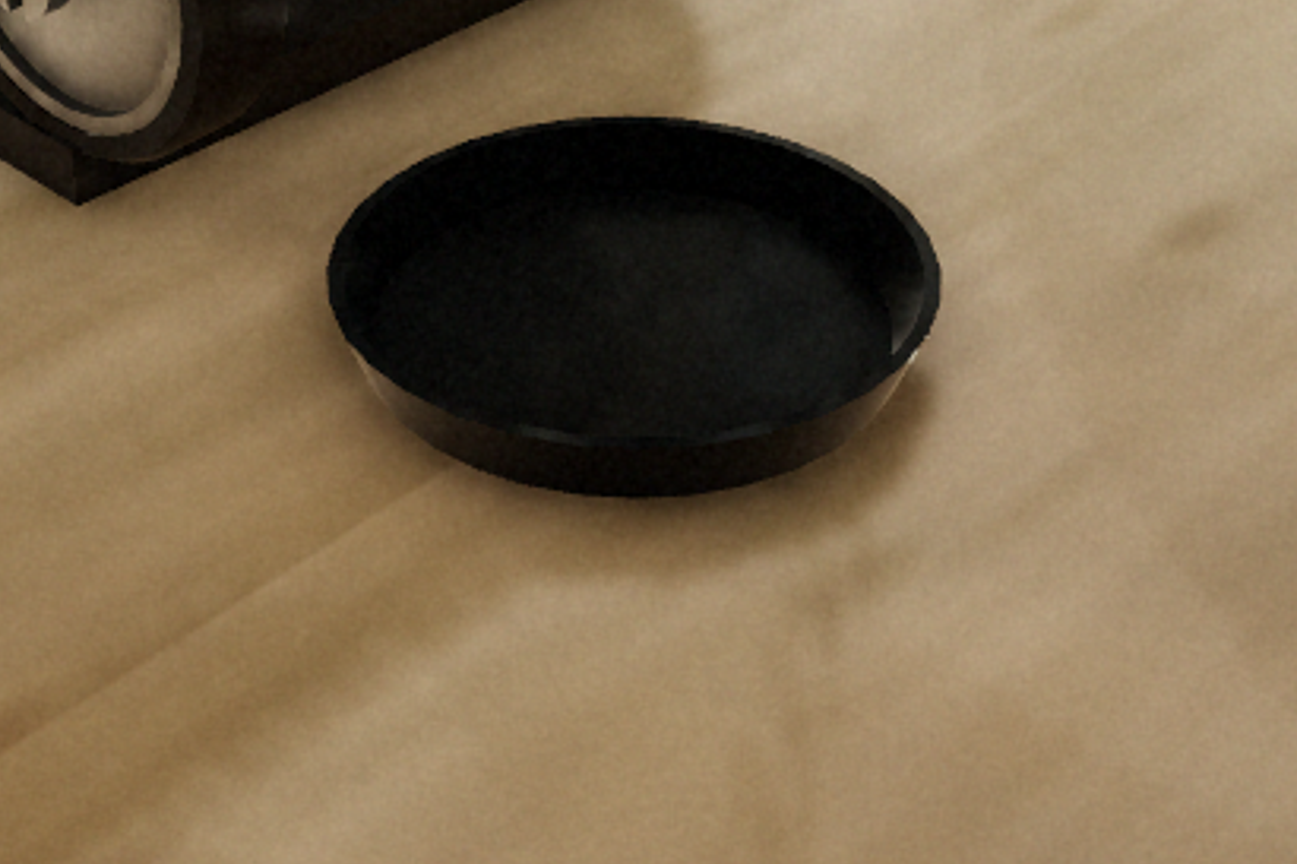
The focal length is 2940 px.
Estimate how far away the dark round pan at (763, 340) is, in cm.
105.6
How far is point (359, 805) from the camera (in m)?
0.891
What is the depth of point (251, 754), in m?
0.910
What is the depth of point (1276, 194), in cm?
116.6
